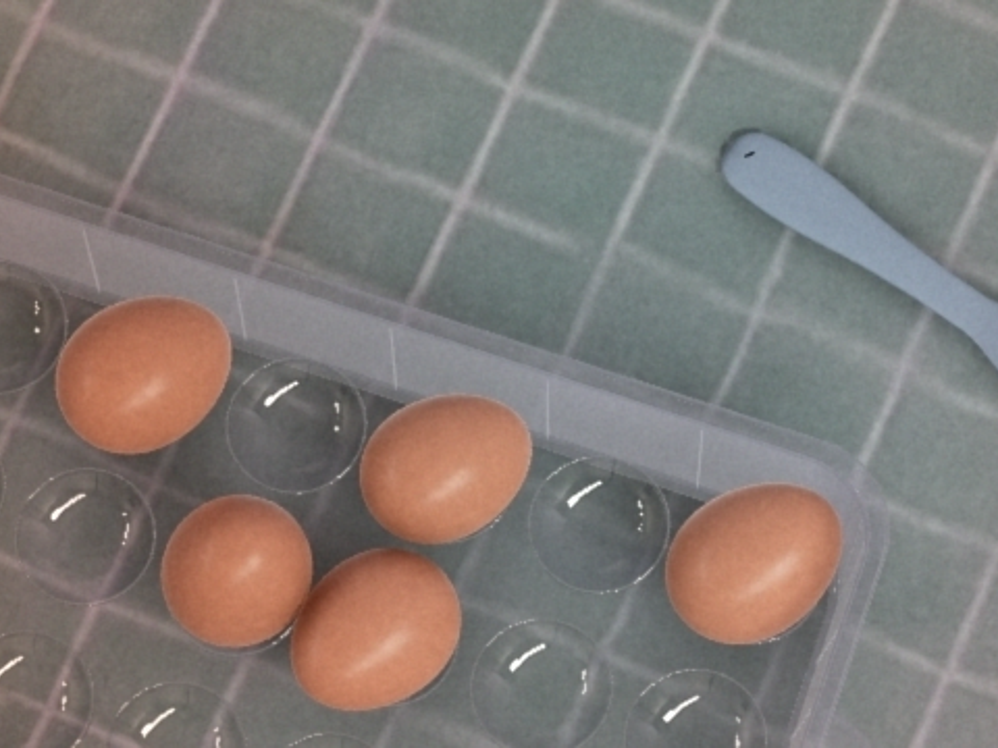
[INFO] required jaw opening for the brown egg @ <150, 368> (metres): 0.05
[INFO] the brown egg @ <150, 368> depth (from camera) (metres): 1.35
